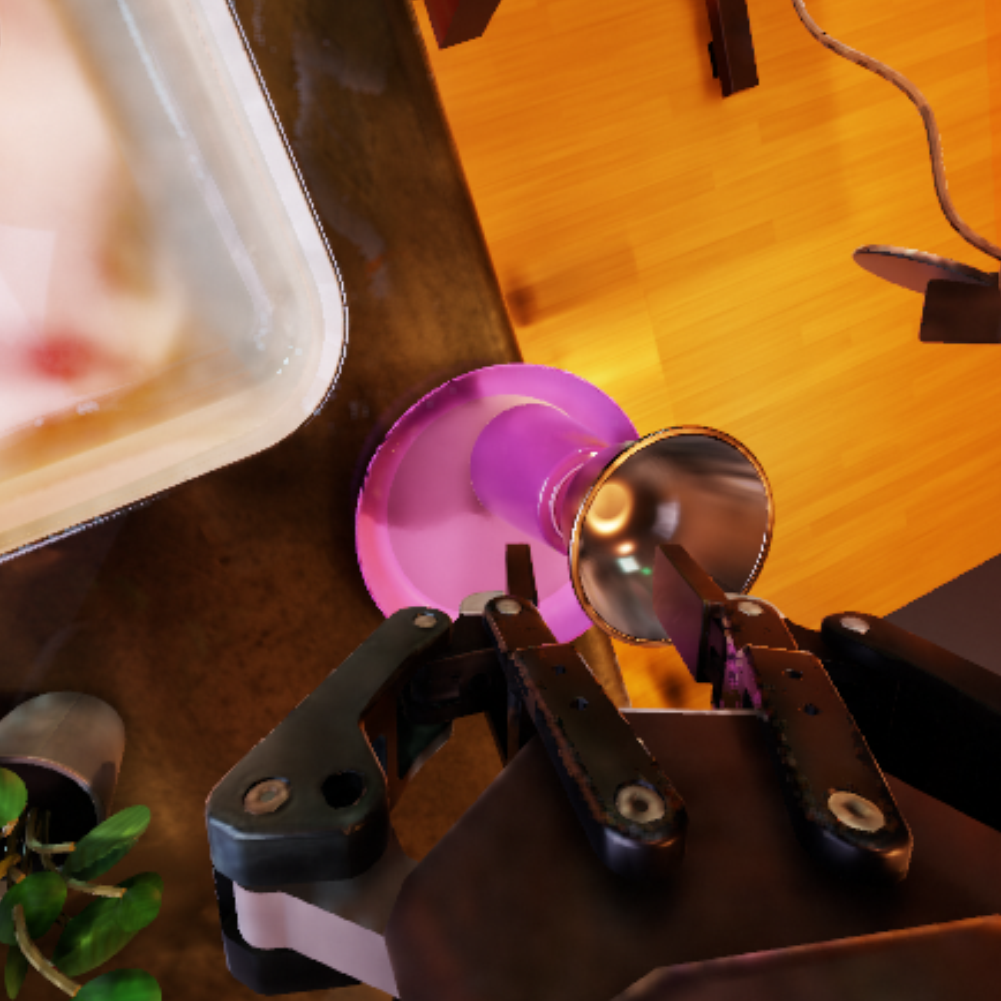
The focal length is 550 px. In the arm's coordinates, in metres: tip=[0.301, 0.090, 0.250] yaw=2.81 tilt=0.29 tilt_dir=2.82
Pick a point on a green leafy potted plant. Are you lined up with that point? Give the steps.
Green leafy potted plant: pixel (61, 755)
Going straight down, the gripper lands at: (452, 452)
Offset right in the picture ~ -0.206 m
Offset up in the picture ~ -0.120 m
Picture right, in the arm's axes = (cos(yaw), sin(yaw)) = (cos(2.81), sin(2.81)) = (-0.946, 0.326)
Picture up, in the arm's axes = (-sin(yaw), cos(yaw)) = (-0.326, -0.946)
Move = offset right * picture right + offset up * picture up = -0.206 * (-0.946, 0.326) + (-0.120) * (-0.326, -0.946) = (0.234, 0.046) m
New position = tip + move = (0.301, 0.090) + (0.234, 0.046) = (0.535, 0.136) m
Length of the move = sqrt(0.234**2 + 0.046**2) = 0.238 m
Lined up (within 0.02 m)? 0.238 >= 0.02, so no
